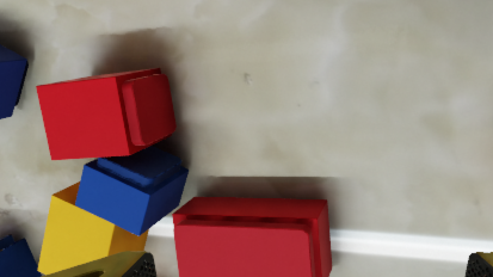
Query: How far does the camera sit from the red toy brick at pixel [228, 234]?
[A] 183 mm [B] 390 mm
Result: [A]
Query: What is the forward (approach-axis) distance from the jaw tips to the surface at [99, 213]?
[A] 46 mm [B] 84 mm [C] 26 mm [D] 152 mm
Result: [B]
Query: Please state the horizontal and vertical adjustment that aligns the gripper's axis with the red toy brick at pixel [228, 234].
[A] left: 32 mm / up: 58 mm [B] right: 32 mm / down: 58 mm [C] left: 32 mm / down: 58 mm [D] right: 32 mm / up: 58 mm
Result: [C]
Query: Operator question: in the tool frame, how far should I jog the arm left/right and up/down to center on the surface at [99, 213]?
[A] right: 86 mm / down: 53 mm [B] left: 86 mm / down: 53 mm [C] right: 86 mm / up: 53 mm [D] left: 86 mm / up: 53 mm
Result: [B]
